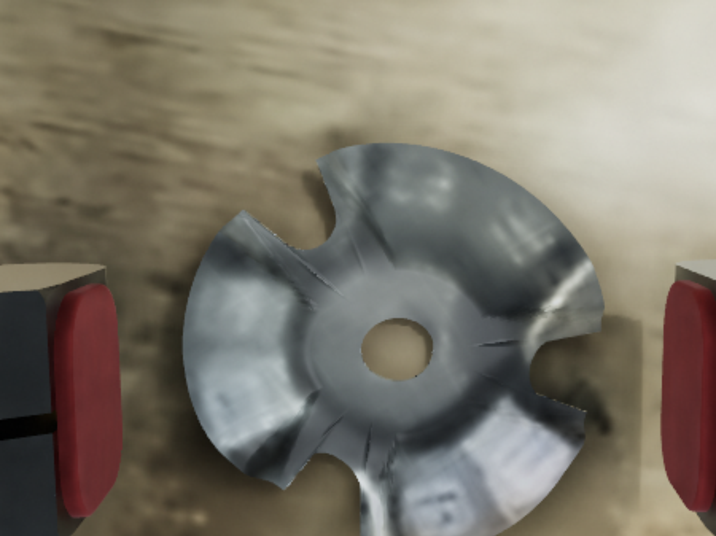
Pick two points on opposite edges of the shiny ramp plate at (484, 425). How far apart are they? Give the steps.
Actual size ≈ 8.5 cm
Edges: (220, 229), (578, 450)
Size in the image = √((578 - 220)² + (450 - 229)²) = 421 px
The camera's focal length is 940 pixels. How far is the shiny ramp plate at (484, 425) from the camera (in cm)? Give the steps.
Distance from the camera = focal length × actual size / size in the image = 940 × 8.5 / 421 = 19.0 cm
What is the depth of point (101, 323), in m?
0.149
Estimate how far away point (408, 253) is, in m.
0.193
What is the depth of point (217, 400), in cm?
18.9
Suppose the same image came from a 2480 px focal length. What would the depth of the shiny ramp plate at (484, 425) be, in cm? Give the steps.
Distance from the camera = focal length × actual size / size in the image = 2480 × 8.5 / 421 = 50.1 cm
